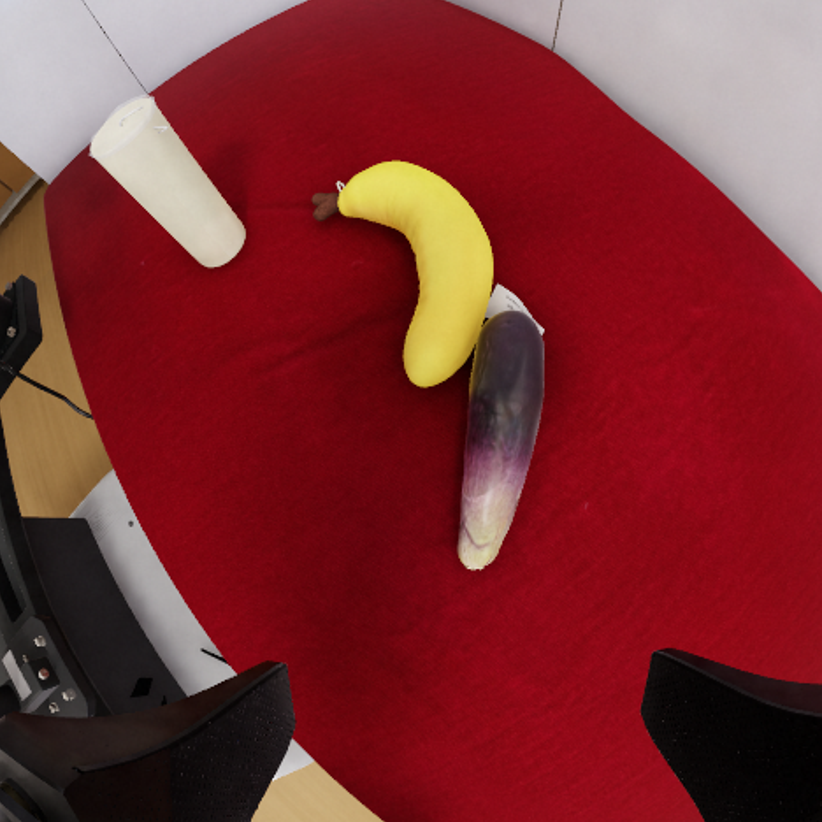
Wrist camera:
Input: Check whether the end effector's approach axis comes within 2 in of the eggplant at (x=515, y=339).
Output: No.
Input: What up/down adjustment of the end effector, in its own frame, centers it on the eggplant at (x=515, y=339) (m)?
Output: Up: 0.12 m.
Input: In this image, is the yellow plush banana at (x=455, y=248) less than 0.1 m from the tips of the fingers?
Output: No.
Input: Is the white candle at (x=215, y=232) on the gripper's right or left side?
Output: Left.
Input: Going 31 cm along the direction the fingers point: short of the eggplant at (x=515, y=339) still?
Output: No.
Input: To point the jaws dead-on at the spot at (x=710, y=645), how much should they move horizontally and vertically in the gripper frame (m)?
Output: Right: 0.19 m / down: 0.09 m.
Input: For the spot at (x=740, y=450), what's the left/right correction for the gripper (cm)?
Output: Right: 21 cm.
